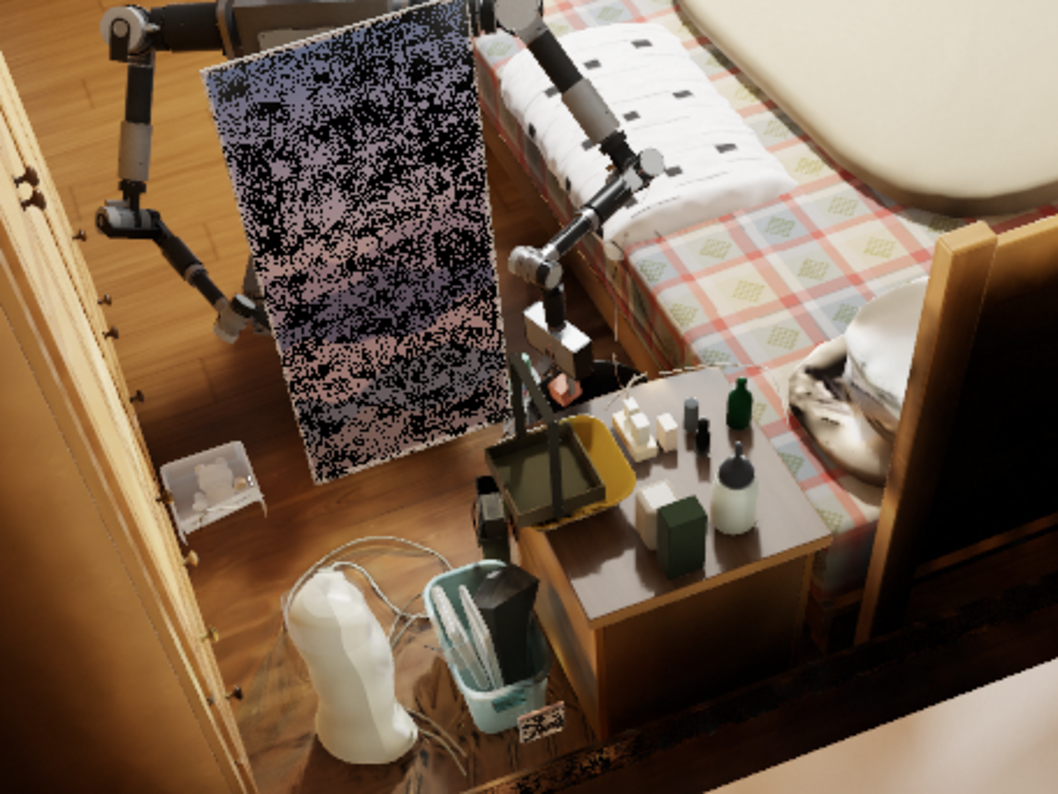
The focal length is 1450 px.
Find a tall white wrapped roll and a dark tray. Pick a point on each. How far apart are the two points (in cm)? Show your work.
Tall white wrapped roll: at (353, 660), depth ≈ 260.8 cm
Dark tray: at (534, 486), depth ≈ 255.9 cm
Gap across the image ≈ 44.7 cm
Depth gap = 260.8 − 255.9 = 4.9 cm
Straight-line distance = √(gap across the image² + depth gap²) = √(44.7² + 4.9²) = 45.0 cm
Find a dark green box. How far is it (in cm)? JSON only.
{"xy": [678, 544], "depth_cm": 242.7}
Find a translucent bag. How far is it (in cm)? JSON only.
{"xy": [212, 493], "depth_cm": 329.0}
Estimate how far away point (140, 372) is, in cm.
362.9
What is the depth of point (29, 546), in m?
1.922
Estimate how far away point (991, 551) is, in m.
2.823
